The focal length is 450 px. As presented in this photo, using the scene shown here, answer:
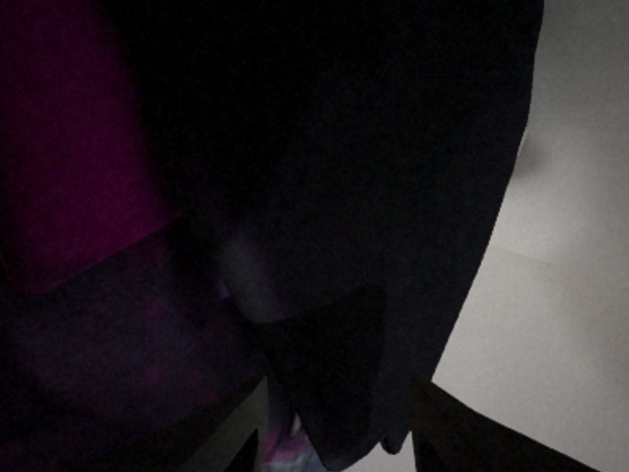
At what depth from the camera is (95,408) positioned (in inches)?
3.87

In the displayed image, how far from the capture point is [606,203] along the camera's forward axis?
1.083 feet

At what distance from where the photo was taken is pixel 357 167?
0.331 ft

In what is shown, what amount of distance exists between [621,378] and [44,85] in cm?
37.8

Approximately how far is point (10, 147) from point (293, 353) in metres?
0.074

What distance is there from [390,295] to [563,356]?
257mm

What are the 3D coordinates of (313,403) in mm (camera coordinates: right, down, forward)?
(0, 49, 133)

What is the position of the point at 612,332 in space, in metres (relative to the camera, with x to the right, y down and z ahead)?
(0.235, 0.076, 0.337)

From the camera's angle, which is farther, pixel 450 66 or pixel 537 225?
pixel 537 225

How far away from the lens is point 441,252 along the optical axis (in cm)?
15.8

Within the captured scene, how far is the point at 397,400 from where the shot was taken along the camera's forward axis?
0.577 feet

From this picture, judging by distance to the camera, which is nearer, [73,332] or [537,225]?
[73,332]

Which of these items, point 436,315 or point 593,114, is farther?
point 593,114

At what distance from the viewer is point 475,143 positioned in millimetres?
152

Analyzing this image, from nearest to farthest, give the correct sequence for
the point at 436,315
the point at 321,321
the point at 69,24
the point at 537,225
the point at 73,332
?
the point at 69,24, the point at 73,332, the point at 321,321, the point at 436,315, the point at 537,225

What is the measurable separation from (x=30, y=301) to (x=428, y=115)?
9.9 cm

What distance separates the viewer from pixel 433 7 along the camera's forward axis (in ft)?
0.357

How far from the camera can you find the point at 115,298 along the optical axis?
9.4 cm

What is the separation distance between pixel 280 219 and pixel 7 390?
56 mm

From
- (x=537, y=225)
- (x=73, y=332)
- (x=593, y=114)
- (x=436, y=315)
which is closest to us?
(x=73, y=332)

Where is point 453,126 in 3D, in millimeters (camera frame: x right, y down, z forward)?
(43, -33, 133)

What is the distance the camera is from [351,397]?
0.479 ft
